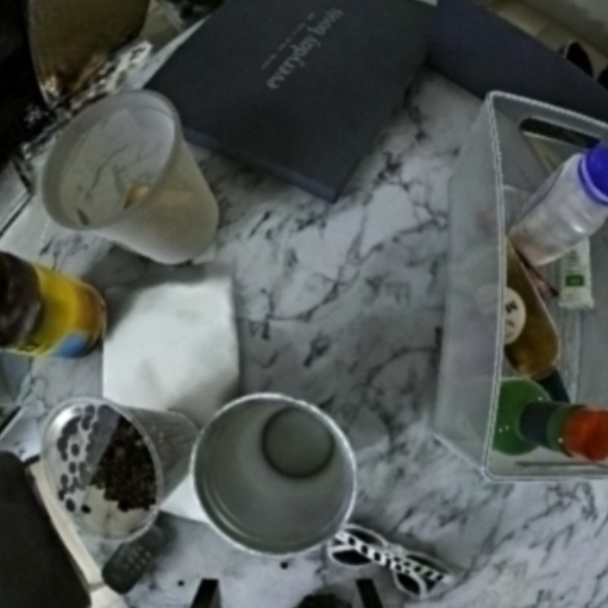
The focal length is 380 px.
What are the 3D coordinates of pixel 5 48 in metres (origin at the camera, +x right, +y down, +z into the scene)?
(-0.478, -0.430, 0.393)

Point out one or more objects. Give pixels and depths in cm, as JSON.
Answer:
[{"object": "blue-capped bottle", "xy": [563, 222], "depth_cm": 22.8}, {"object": "grey cup", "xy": [297, 464], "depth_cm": 30.6}, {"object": "yellow-capped bottle", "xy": [36, 292], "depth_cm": 24.8}, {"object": "white sunglasses", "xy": [422, 581], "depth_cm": 26.0}]

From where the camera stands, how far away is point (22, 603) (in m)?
0.38

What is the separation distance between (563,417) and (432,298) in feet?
0.63

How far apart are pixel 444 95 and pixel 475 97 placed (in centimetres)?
3.7

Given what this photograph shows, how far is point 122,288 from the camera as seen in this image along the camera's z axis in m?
0.35

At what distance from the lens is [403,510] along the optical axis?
0.965 ft

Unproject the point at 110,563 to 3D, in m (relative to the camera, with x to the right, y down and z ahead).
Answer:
(-0.193, 0.259, 0.289)

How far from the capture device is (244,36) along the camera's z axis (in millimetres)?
365

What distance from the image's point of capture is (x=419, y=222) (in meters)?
0.34

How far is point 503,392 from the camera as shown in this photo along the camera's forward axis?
205 millimetres

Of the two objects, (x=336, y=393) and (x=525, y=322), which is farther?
(x=336, y=393)

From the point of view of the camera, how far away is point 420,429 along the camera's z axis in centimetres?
30.7

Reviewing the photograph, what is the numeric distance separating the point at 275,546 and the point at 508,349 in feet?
0.73

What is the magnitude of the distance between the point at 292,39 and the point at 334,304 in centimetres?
29.7

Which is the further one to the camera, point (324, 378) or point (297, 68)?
point (297, 68)

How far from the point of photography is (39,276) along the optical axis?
10.18 inches

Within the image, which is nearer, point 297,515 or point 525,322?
point 297,515
